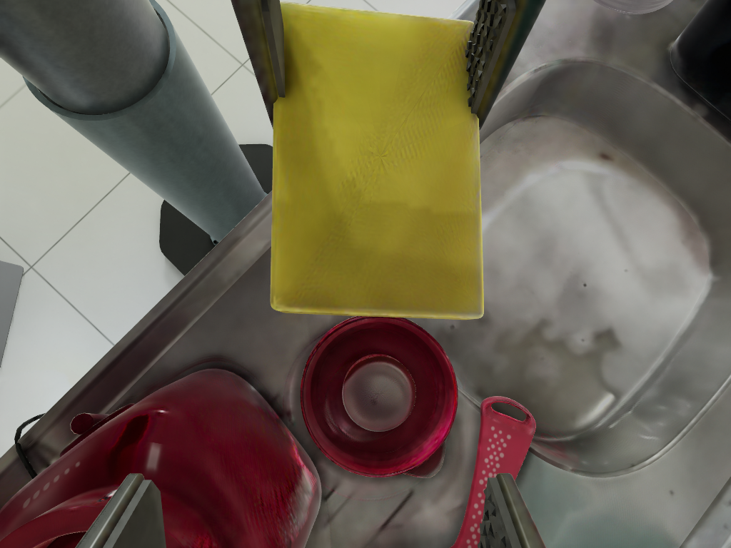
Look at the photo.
Of the red lid @ (400, 377) and the spot at (373, 46), the one nearer the lens is the spot at (373, 46).
The image puts the yellow sponge @ (362, 78) at a depth of 154 millimetres.
Looking through the camera, the spot at (418, 462) is about 353 millimetres away.
The 3D distance between the spot at (196, 204) and the red lid @ (400, 377) comes to 593 millimetres.
The distance from the camera to the spot at (196, 204) is 808 millimetres.
The spot at (403, 83) sits 157 millimetres from the camera.
